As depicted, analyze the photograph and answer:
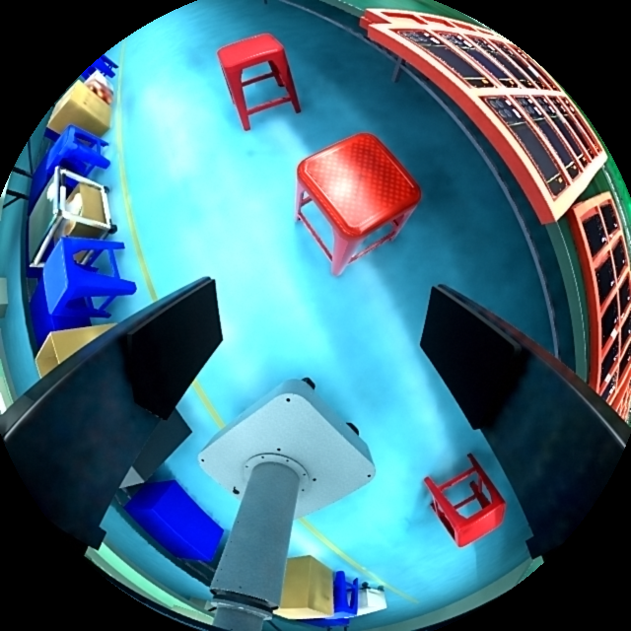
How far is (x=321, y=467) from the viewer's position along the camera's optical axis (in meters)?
0.70

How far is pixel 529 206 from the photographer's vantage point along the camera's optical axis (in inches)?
36.91

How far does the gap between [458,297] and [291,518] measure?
740mm

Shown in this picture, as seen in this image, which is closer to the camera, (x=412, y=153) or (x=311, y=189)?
(x=311, y=189)

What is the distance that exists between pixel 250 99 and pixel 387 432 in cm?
206.7

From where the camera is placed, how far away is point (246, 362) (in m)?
1.03

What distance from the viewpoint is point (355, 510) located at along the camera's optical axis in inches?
42.53

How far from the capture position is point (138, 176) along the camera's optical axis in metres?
0.98

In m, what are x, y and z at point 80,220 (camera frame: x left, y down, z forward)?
(1.243, -0.503, 0.694)

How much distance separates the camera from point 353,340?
1.01 metres

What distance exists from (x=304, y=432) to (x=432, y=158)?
1.43m

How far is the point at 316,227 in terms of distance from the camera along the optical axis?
98.7cm

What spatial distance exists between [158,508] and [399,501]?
1504 mm

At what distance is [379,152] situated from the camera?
531 millimetres

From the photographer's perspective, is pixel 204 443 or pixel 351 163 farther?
pixel 204 443

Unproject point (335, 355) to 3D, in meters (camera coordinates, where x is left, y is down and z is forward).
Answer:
(-0.090, 0.178, 1.020)

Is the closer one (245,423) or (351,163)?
(351,163)
